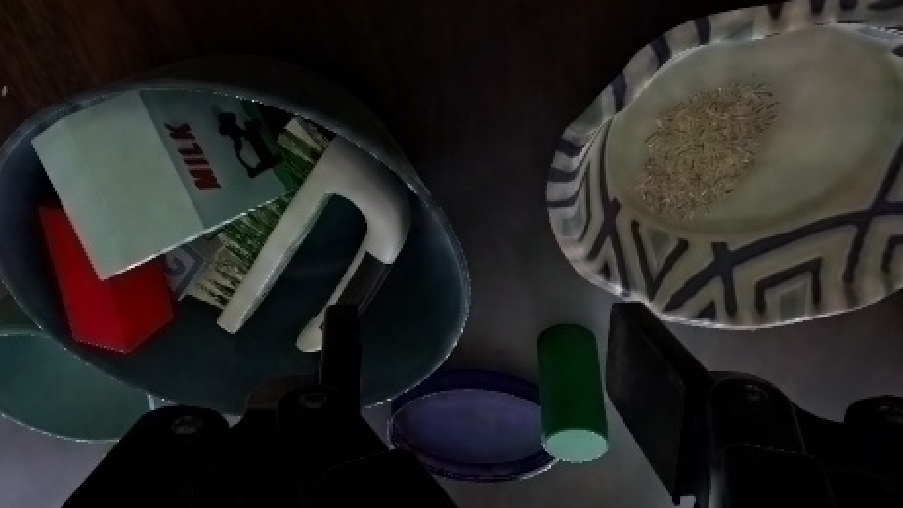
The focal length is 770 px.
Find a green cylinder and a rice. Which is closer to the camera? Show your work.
Green cylinder: at (571, 438), depth ≈ 34.1 cm
Rice: at (694, 172), depth ≈ 30.0 cm
Depths: 30.0 < 34.1
Closer to the camera: rice
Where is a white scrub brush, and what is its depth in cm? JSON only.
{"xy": [257, 229], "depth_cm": 30.9}
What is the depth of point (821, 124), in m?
0.28
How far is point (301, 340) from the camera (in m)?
0.33
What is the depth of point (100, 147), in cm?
23.9
